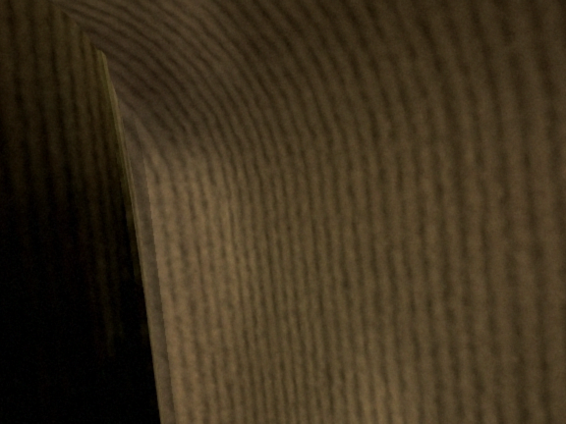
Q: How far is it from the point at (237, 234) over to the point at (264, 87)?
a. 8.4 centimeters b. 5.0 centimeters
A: b
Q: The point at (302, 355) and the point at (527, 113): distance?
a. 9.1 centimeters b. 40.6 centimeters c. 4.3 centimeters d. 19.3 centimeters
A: a
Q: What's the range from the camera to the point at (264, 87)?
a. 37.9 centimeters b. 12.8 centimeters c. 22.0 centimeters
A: b
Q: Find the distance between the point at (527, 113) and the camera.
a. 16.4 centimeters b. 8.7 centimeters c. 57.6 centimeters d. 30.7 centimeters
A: b
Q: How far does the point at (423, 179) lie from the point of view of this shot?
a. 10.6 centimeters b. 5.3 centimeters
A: a
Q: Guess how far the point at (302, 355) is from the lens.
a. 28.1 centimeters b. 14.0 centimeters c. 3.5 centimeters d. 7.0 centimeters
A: b
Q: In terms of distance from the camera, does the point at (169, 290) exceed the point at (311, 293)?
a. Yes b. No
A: a
